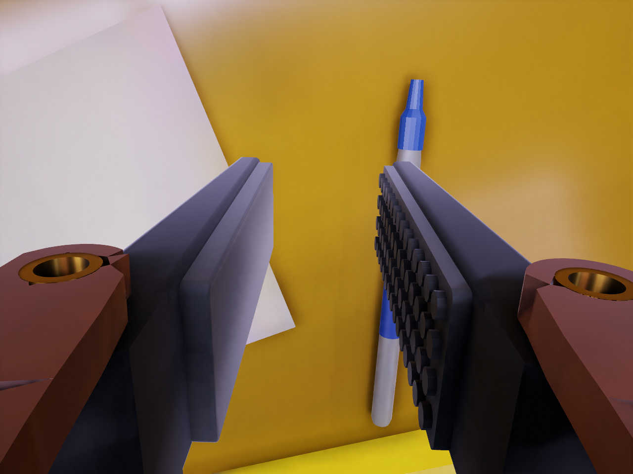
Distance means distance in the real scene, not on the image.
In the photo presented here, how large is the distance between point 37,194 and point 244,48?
9.6 centimetres

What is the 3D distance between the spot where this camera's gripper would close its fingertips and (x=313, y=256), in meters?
0.086

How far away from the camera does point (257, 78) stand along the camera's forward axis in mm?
175

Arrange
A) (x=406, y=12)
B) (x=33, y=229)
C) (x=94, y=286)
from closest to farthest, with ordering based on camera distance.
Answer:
(x=94, y=286) → (x=406, y=12) → (x=33, y=229)

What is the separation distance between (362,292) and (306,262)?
26mm

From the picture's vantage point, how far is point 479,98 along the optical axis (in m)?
0.176

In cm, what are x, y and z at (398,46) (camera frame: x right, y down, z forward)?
(2.9, -6.6, 17.1)

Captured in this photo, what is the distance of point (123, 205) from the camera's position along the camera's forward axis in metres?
0.187

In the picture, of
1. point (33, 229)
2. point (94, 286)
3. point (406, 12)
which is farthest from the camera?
point (33, 229)

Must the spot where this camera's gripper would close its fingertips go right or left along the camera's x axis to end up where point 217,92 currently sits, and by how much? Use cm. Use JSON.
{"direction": "left", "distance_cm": 3.7}

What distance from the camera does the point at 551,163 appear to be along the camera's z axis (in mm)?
182

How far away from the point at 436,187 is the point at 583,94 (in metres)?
0.124

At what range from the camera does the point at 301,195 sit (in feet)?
0.613

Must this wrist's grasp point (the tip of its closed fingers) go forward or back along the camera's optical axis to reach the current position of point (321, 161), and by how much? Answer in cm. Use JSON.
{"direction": "forward", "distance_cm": 7.4}

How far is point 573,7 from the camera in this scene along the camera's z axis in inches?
6.56

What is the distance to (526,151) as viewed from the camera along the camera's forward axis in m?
0.181

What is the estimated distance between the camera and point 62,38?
0.172 m

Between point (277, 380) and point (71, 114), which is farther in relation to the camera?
point (277, 380)

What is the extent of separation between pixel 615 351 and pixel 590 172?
178 mm

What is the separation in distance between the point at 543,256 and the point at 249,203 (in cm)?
15.3

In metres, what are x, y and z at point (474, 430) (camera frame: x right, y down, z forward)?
(0.015, 0.019, 0.047)

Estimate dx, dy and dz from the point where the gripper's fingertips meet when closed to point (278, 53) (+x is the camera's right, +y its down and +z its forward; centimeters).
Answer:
(-1.5, -5.8, 6.3)

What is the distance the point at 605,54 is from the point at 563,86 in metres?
0.017

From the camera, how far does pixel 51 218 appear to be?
0.622ft

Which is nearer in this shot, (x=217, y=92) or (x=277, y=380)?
(x=217, y=92)

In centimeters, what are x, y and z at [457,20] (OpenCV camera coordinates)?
(4.8, -7.4, 16.8)
